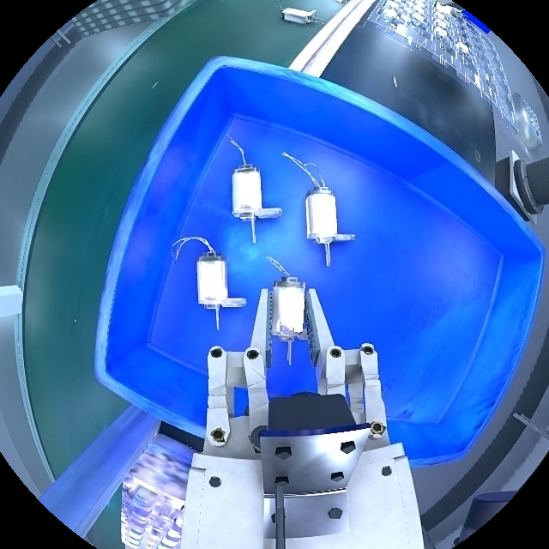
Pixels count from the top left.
1. Guess how far the belt rail at pixel [328, 33] is from the lens. (Unit: cm) Format: JSON
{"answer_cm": 19.1}
2. To grab the belt rail at pixel [328, 33], do I steer left or right? Format: JSON
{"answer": "right"}
